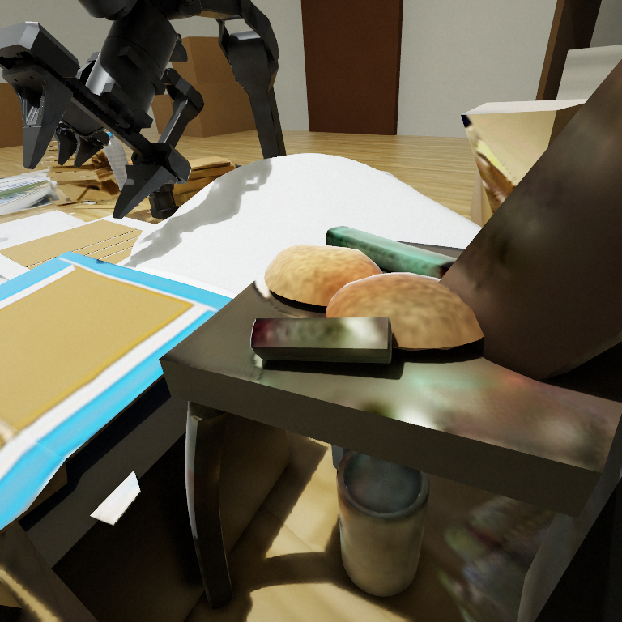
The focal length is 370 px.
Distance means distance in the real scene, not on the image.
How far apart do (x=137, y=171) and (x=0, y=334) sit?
22.0cm

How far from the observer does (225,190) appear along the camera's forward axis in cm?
52.5

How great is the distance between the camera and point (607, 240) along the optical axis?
0.338ft

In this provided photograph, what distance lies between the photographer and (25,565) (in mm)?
308

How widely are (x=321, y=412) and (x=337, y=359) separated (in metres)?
0.022

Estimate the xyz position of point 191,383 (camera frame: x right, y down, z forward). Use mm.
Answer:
(-53, 32, 163)

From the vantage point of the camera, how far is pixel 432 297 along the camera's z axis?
5.91 inches

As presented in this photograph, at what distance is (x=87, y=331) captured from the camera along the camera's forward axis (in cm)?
28.9

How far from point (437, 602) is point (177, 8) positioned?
0.598m

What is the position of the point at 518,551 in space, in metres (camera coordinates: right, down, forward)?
(0.164, 0.190, 0.292)

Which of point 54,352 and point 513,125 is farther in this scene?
point 513,125

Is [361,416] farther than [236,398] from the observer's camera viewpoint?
No

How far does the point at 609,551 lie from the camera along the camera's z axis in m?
0.154

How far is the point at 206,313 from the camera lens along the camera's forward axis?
0.989ft

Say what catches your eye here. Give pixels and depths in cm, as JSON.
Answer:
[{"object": "golden-tan dome", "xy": [439, 317], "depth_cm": 14.4}, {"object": "grey cylindrical container", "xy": [372, 505], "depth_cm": 23.2}, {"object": "small elongated block", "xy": [364, 338], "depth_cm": 13.3}]

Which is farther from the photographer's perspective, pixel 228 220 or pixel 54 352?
pixel 228 220

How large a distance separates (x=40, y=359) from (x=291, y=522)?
0.239 m

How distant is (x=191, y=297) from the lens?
1.049 ft
